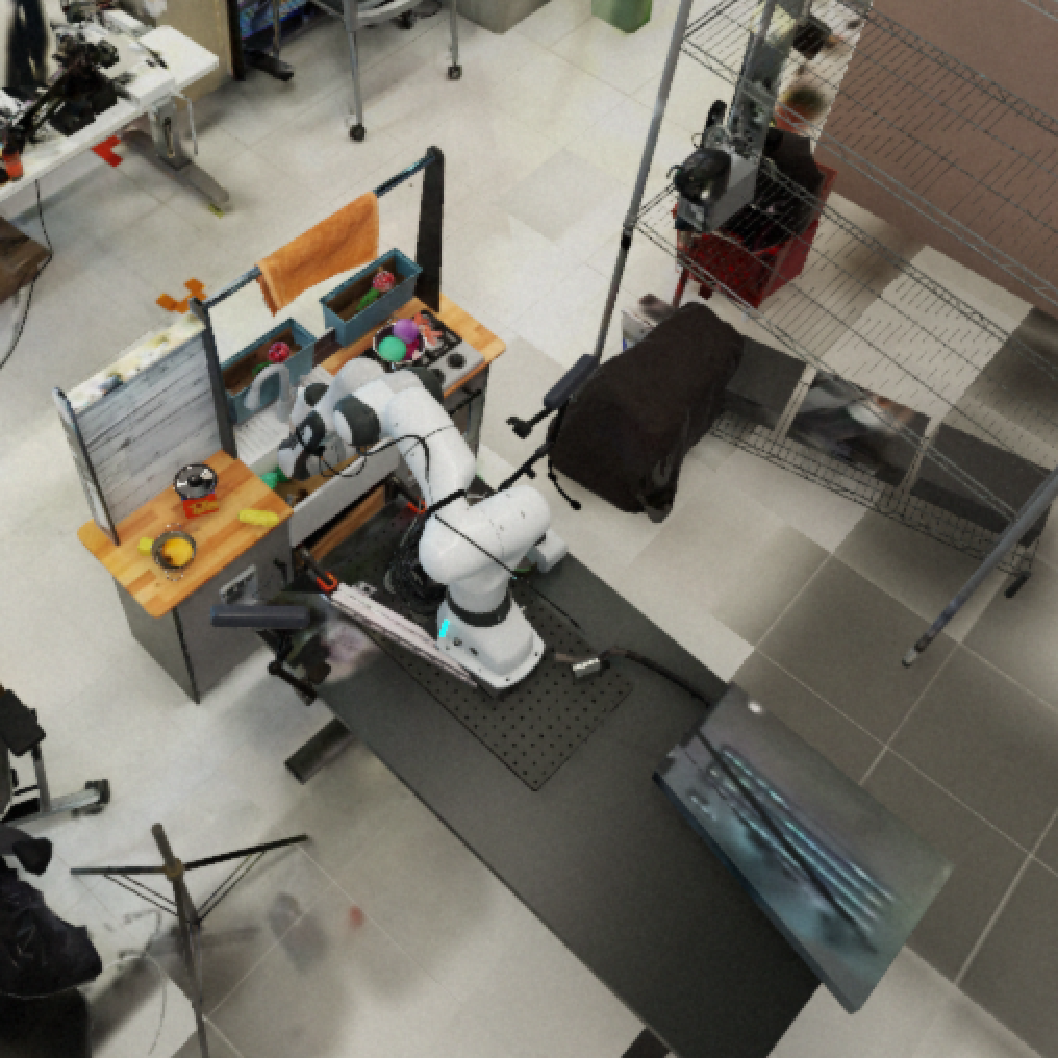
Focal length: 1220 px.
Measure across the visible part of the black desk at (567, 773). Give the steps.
Real span ≈ 60.1 cm
Opposite edges: (484, 864), (685, 648)
Span in pixels = sqrt((685 - 484)^2 + (864 - 648)^2) = 295 px
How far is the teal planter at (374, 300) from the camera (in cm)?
313.1
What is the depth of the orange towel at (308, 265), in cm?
271.4
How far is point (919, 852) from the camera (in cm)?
219.9
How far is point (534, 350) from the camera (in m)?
3.840
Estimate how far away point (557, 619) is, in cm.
248.8
